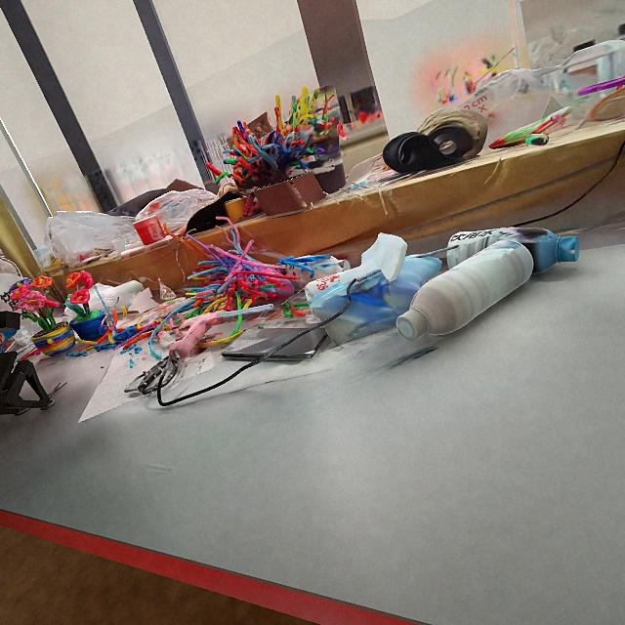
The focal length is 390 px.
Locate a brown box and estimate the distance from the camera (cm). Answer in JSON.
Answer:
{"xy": [301, 191], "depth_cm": 78.0}

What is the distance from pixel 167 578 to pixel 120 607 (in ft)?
0.44

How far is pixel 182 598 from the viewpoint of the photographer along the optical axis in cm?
105.0

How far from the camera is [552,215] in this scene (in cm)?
54.1

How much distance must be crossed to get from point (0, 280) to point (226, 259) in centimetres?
50.1

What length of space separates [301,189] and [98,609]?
4.176 ft

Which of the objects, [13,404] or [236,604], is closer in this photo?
[13,404]

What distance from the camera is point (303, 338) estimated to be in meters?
0.52

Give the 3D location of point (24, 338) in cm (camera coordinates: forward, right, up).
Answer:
(89.2, -66.2, -6.0)

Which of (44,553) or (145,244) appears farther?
(44,553)

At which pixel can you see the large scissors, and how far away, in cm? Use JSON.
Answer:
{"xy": [149, 379], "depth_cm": 52.5}

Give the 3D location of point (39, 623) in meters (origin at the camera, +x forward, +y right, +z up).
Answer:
(1.111, -0.783, -0.892)

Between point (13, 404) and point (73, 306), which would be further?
point (73, 306)

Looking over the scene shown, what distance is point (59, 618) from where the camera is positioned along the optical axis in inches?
43.55

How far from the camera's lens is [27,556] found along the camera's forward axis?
1374 mm

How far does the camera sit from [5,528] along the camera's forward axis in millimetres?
1553

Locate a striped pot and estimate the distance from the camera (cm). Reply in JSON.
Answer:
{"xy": [62, 338], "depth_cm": 78.7}

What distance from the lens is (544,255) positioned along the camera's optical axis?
472 mm

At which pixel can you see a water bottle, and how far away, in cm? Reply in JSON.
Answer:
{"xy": [456, 296], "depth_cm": 40.0}

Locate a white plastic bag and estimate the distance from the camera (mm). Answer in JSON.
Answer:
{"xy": [82, 236], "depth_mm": 1200}

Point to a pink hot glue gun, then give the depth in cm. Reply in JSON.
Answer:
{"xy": [194, 331], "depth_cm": 59.0}

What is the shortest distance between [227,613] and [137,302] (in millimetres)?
810

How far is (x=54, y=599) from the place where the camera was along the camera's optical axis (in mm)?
1173
